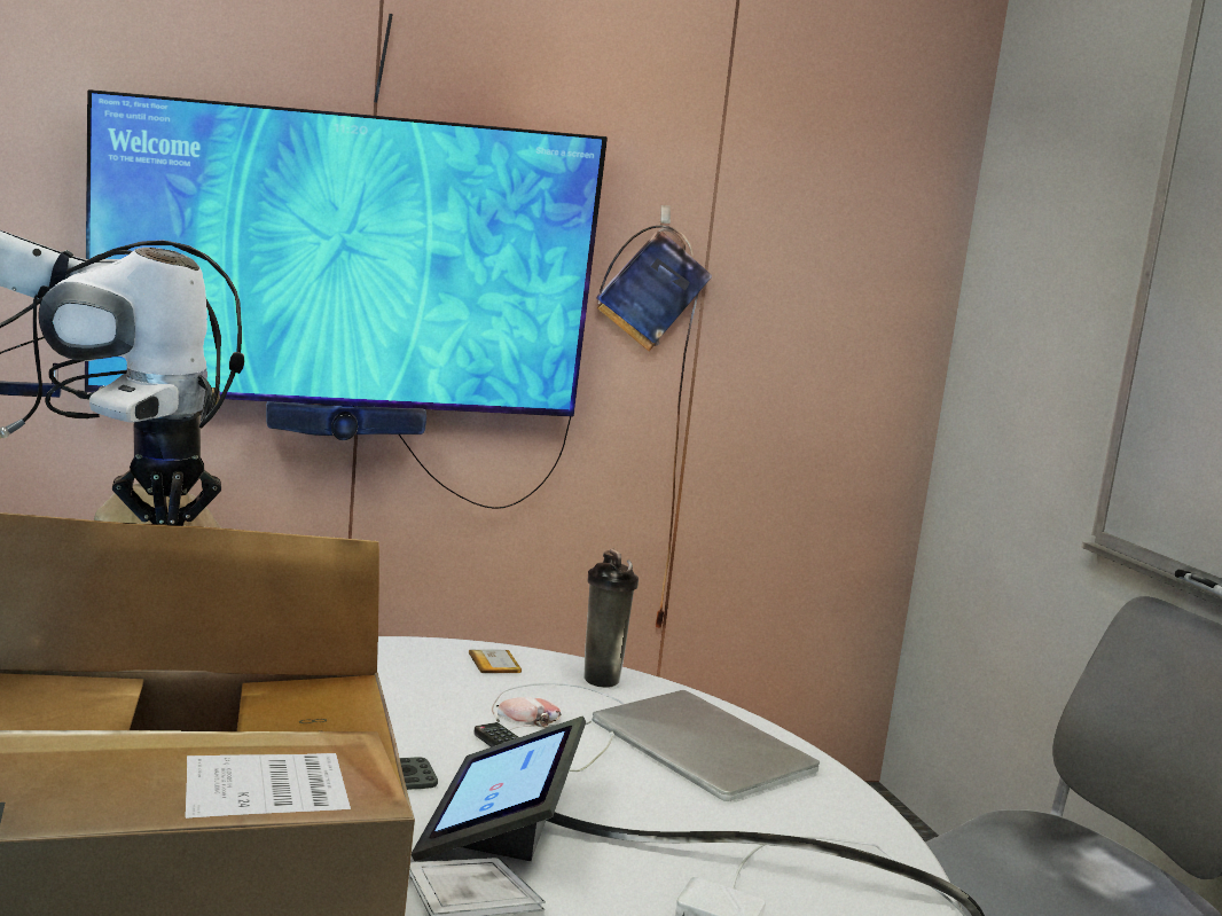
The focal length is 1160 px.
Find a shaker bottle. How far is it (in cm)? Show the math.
Position in the image: (612, 601)
Edge pixels: (608, 687), (614, 548)
Span in the image = √((614 − 608)² + (687 − 548)²) = 139 px
Actual span ≈ 25.7 cm
Depth = focal length × actual span / span in the image = 1160 × 25.7 / 139 = 214.5 cm
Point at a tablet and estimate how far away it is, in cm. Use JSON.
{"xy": [519, 788], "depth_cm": 155.9}
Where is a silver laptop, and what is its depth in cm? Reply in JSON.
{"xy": [688, 730], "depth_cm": 193.2}
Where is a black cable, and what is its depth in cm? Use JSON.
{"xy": [584, 828], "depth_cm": 159.8}
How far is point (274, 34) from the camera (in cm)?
274.6
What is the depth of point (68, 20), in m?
2.67
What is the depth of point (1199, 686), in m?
2.10
